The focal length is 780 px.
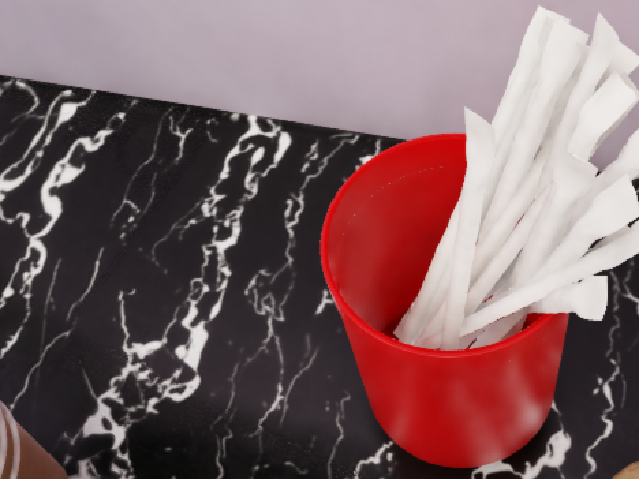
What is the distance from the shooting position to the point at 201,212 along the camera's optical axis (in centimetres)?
53.6

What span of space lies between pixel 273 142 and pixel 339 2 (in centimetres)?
13.5

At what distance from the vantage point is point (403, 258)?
41.8 centimetres

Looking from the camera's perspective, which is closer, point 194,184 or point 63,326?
point 63,326

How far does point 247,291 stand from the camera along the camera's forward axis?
0.50 m

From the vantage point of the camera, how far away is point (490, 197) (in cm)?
34.3

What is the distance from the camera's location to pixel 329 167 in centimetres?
53.7

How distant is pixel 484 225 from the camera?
0.35 meters

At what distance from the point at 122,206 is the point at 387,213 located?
0.24 m

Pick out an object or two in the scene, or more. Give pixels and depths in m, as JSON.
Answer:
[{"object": "white wrapped straws", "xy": [575, 182], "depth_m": 0.246}, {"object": "wrapped straw", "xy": [473, 208], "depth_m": 0.280}]

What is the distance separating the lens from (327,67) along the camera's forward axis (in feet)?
1.65

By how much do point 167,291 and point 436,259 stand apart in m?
0.20

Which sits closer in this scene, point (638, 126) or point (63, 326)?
point (638, 126)

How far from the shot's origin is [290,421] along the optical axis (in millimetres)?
447

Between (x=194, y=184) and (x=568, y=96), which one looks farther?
(x=194, y=184)

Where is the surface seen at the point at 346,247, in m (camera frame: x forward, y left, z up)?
(0.358, -0.012, -0.004)

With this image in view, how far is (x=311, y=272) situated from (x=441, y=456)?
0.488 ft

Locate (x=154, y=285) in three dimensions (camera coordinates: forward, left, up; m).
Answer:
(0.512, 0.107, -0.030)
